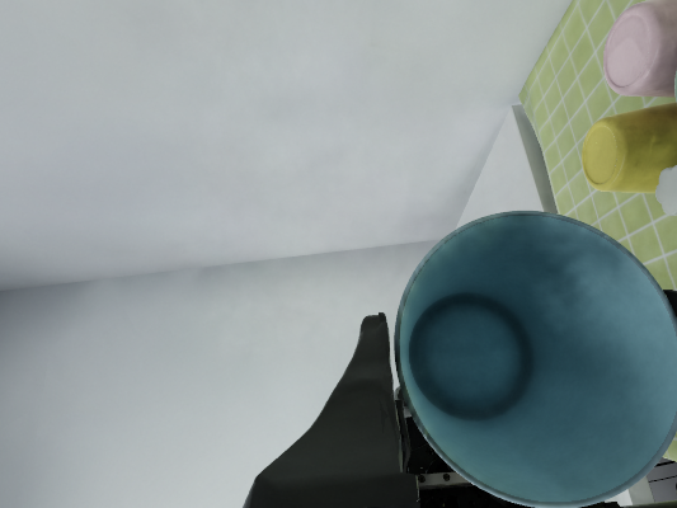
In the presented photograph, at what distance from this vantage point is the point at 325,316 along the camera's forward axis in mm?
1663

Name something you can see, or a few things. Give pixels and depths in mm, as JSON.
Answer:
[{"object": "light blue cup", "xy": [574, 363], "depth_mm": 147}]

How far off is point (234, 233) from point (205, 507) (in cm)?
94.4

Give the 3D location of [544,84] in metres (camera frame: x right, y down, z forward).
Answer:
(0.333, -0.275, 0.657)

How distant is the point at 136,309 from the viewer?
1.739 metres

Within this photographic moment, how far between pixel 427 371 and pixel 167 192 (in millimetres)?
988

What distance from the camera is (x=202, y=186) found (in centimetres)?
102.1

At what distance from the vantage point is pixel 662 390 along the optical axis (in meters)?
0.106

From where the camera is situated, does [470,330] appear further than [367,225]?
No

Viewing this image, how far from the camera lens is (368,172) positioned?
3.385 ft

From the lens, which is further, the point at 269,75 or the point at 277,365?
the point at 277,365

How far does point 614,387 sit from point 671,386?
0.071 feet

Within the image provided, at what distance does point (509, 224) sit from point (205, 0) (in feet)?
1.767

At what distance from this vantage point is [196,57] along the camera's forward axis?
60.8 centimetres

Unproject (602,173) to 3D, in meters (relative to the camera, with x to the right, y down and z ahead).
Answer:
(0.207, -0.063, 0.314)

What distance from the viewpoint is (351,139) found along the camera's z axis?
86.8 centimetres

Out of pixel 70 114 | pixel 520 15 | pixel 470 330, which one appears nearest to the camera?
pixel 470 330

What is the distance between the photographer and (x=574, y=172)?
1.955ft
